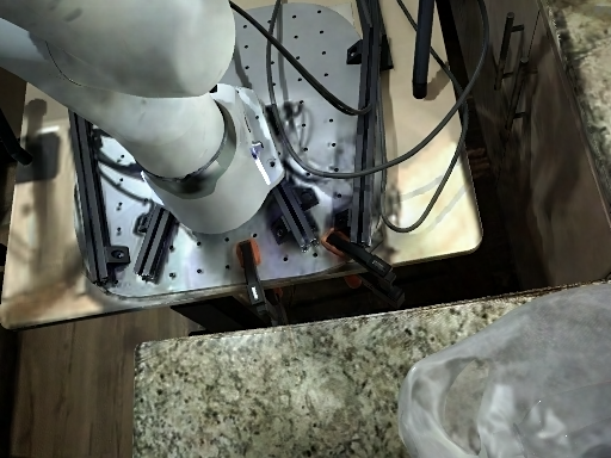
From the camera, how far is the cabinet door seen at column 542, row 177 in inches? 39.5
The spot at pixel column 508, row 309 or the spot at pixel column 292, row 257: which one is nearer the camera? spot at pixel column 508, row 309
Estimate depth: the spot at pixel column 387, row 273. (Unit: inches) 28.4
